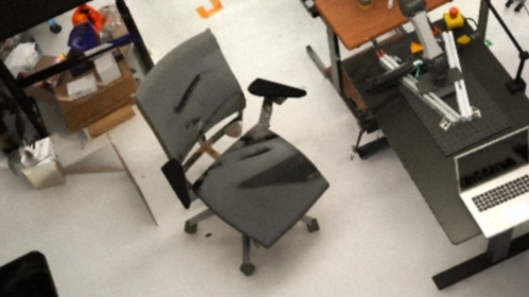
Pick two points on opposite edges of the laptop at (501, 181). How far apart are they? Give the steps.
True size ~ 33.5 cm
Edge pixels: (486, 144), (520, 224)
Apparent size = sqrt((520 - 486)**2 + (224 - 144)**2) = 87 px
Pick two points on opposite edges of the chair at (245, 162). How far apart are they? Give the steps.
True size ~ 94.9 cm
Edge pixels: (195, 36), (277, 240)
Apparent size = sqrt((277 - 195)**2 + (240 - 36)**2) = 220 px
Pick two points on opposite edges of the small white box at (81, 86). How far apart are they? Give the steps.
True size ~ 16.9 cm
Edge pixels: (68, 92), (96, 80)
Apparent size = sqrt((96 - 68)**2 + (92 - 80)**2) = 30 px
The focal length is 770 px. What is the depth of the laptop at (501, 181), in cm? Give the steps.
Distance from the camera = focal length * true size / apparent size = 770 * 33.5 / 87 = 296.5 cm
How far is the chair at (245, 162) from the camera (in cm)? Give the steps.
Distance from the camera = focal length * true size / apparent size = 770 * 94.9 / 220 = 332.1 cm
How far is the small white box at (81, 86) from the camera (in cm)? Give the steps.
Distance from the camera = focal length * true size / apparent size = 770 * 16.9 / 30 = 433.8 cm
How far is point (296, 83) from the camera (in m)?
4.353
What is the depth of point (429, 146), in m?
3.170
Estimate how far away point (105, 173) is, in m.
4.270
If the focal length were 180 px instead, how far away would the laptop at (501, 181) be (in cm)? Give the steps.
Distance from the camera = focal length * true size / apparent size = 180 * 33.5 / 87 = 69.3 cm
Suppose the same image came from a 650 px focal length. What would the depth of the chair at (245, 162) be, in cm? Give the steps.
Distance from the camera = focal length * true size / apparent size = 650 * 94.9 / 220 = 280.4 cm
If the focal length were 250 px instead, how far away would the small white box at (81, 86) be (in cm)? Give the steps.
Distance from the camera = focal length * true size / apparent size = 250 * 16.9 / 30 = 140.8 cm
